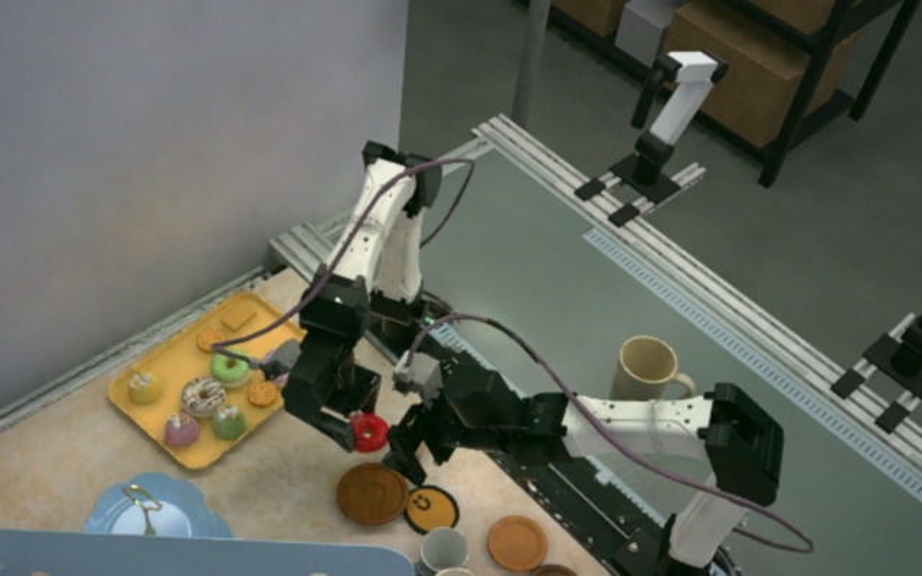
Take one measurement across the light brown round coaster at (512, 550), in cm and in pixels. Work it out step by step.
Real span ≈ 9.0 cm
Edges: (486, 544), (547, 544)
Span in pixels = 547 - 486 = 61 px
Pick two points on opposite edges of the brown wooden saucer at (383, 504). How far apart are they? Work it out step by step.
Real span ≈ 10.9 cm
Edges: (336, 493), (408, 493)
Span in pixels = 408 - 336 = 72 px
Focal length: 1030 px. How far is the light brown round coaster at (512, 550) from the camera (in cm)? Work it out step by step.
Distance = focal length · real span / span in pixels = 1030 · 9.0 / 61 = 152.0 cm
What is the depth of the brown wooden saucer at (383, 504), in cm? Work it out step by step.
Distance = focal length · real span / span in pixels = 1030 · 10.9 / 72 = 155.9 cm
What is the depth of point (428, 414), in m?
1.35
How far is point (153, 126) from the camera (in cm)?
150.9
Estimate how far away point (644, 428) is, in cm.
120.2
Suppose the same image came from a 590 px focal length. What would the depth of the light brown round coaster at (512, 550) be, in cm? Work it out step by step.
Distance = focal length · real span / span in pixels = 590 · 9.0 / 61 = 87.0 cm
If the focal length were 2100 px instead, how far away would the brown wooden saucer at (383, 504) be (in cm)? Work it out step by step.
Distance = focal length · real span / span in pixels = 2100 · 10.9 / 72 = 317.9 cm
